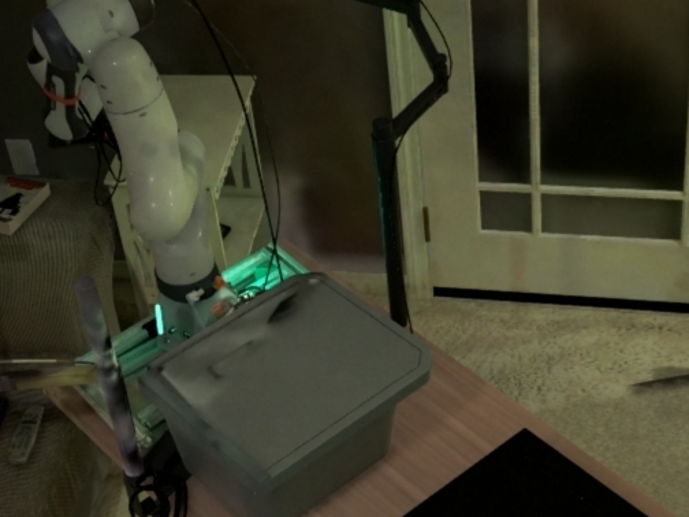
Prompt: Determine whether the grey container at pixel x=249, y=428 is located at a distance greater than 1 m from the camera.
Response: yes

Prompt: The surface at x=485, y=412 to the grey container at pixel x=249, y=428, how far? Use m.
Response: Estimated: 0.49 m.

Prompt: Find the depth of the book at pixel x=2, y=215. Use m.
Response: 3.40 m.

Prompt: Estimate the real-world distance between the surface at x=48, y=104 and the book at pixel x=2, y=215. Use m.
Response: approx 0.53 m

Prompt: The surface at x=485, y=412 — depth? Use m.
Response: Roughly 2.81 m.

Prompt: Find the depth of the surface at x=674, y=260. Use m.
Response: Somewhere near 3.90 m.

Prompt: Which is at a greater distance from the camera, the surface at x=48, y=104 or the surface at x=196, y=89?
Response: The more distant is the surface at x=196, y=89.

